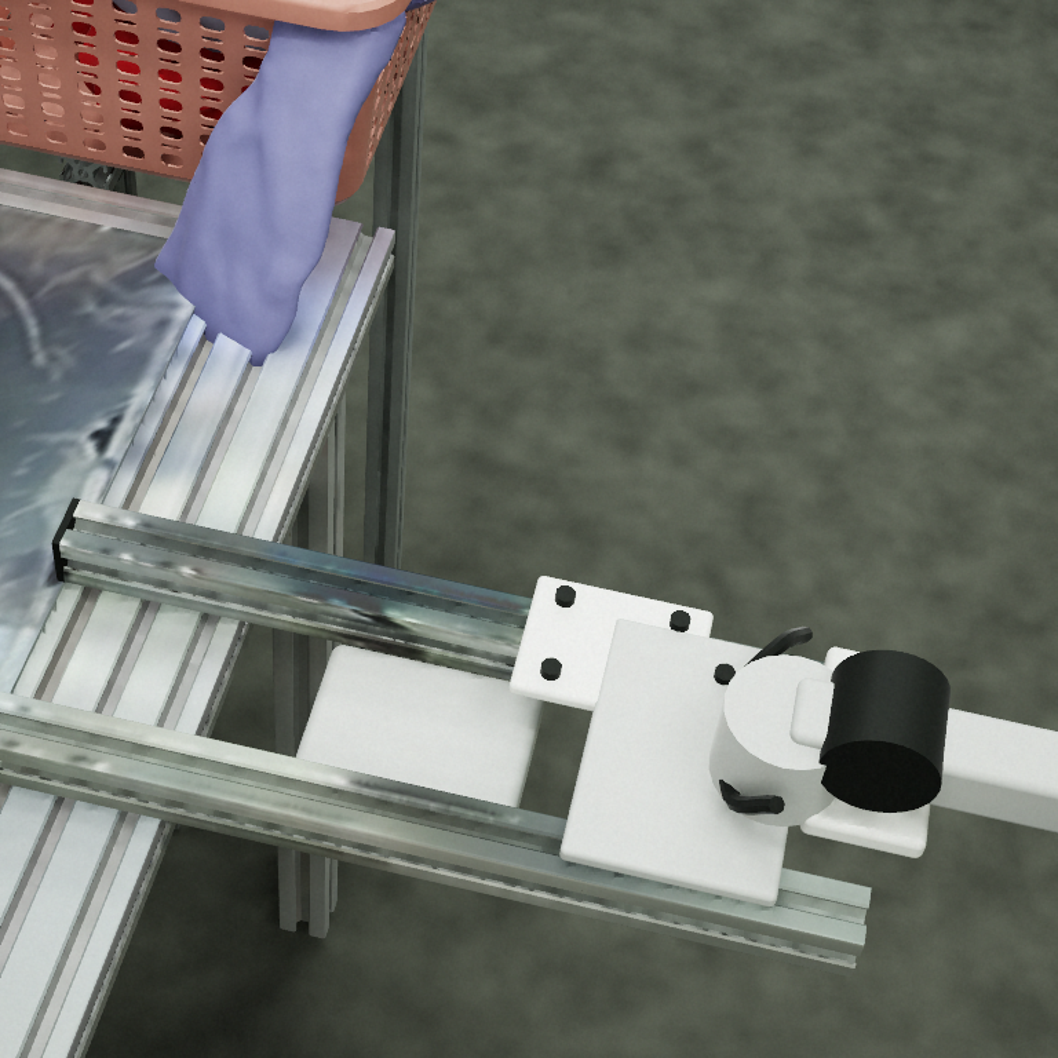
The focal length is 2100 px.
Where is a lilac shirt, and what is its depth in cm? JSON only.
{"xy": [230, 245], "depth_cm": 111.9}
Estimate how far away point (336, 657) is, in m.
1.00
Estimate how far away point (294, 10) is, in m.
1.06
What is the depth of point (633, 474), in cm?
211.6
